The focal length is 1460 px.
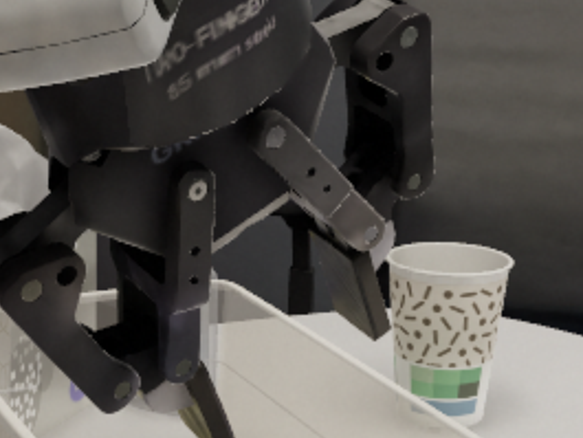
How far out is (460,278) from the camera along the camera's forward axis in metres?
0.972

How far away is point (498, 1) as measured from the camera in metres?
1.989

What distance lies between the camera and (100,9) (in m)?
0.254

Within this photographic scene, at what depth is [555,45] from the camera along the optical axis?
6.496ft

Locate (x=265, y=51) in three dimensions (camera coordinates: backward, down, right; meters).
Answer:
(-0.337, -0.038, -0.006)

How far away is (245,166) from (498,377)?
0.766 m

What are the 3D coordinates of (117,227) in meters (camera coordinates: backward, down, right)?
(-0.368, 0.002, -0.044)

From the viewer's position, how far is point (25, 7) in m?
0.256

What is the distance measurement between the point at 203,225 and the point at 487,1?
1664 millimetres

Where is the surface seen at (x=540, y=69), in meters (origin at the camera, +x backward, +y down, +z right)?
(-1.981, -0.200, 0.333)

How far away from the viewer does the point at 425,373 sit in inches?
39.33

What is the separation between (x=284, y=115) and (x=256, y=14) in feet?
0.191

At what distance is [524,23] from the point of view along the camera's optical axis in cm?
198.6

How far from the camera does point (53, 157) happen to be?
0.366 meters

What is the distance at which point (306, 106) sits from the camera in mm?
389
